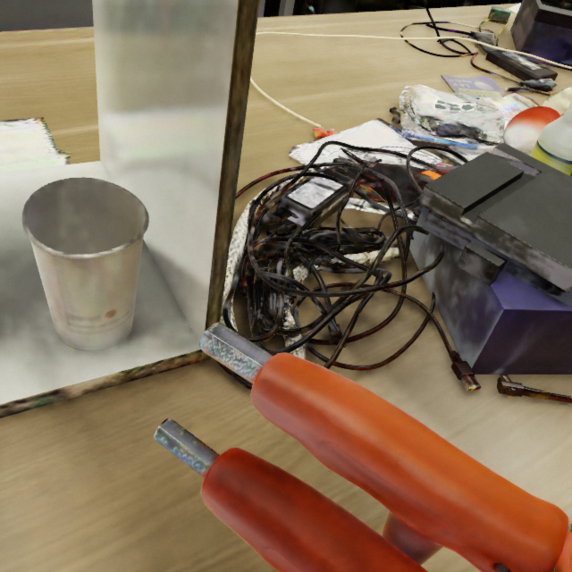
(1) Check whether the distance from the camera to the tapered cup at (91, 267) is below 49 centimetres.
Solution: Yes.
(2) In terms of distance from the camera, does the long power supply at (517, 64) exceed the spot at pixel (125, 47)?
Solution: Yes.
(3) How far from the camera would you say the tall hex key at (286, 542) is?
Solution: 15.8 centimetres.
(4) The spot at pixel (527, 509) vs the short dark cable at (510, 391): is the first one nearer the camera?
Solution: Yes.
(5) How far away does the spot at pixel (26, 240) sit from the point where this was shot?
Solution: 53.1 centimetres.
(6) From the camera's point of view, is the spot at pixel (454, 368) or the spot at pixel (290, 360) farther away?
Solution: The spot at pixel (454, 368).
(7) Tell me if the spot at pixel (132, 341) is farther away than the spot at pixel (234, 62).
Solution: Yes.
